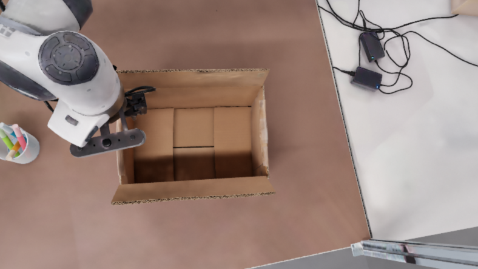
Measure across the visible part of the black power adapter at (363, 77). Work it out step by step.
Actual size ≈ 8.3 cm
Edge pixels: (354, 74), (380, 84)
Apparent size = √((380 − 354)² + (84 − 74)²) = 28 px
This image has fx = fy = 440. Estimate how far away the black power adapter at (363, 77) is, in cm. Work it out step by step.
Depth = focal length × actual size ÷ apparent size = 440 × 8.3 ÷ 28 = 130.4 cm
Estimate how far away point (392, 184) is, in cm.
129.0
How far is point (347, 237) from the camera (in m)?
1.245
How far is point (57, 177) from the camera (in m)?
1.192
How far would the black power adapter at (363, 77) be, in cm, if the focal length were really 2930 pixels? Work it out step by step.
Depth = focal length × actual size ÷ apparent size = 2930 × 8.3 ÷ 28 = 868.5 cm
